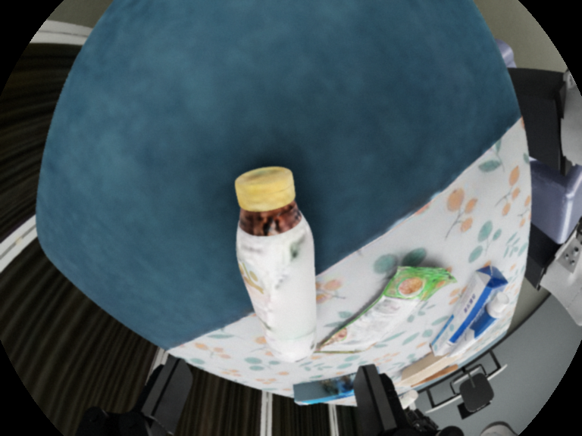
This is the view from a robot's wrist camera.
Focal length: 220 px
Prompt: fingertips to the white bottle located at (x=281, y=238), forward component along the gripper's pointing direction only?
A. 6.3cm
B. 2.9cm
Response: A.

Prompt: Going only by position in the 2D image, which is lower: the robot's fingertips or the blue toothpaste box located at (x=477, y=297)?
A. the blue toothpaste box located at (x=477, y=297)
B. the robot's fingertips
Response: B.

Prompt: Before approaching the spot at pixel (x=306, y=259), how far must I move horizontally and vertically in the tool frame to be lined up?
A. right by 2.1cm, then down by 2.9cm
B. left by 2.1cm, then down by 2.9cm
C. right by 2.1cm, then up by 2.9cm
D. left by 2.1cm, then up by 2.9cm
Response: C.

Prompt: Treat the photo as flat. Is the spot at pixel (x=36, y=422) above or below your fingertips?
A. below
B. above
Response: A.

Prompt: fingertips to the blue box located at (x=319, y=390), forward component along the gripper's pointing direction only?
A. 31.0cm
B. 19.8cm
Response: B.

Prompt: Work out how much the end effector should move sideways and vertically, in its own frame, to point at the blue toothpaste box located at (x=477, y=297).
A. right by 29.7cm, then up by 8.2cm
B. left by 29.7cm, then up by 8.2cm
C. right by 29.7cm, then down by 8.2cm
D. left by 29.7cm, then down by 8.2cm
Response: C.

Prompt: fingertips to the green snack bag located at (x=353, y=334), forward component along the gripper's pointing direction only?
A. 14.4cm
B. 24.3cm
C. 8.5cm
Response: A.

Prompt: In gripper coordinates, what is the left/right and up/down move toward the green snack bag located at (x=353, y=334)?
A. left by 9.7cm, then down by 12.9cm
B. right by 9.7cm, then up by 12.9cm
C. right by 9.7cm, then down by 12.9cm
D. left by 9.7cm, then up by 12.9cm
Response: C.

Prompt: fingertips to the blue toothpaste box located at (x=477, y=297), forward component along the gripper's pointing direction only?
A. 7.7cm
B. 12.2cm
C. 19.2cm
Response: B.

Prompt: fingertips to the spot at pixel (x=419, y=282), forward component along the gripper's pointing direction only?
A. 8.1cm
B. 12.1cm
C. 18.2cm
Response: B.

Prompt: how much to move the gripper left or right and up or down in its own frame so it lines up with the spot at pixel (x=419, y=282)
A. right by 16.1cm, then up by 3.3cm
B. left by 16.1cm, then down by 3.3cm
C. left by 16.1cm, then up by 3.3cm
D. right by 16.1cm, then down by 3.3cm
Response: D.

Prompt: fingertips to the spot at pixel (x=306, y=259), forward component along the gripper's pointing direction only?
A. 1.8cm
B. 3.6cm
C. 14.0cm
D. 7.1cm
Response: D.

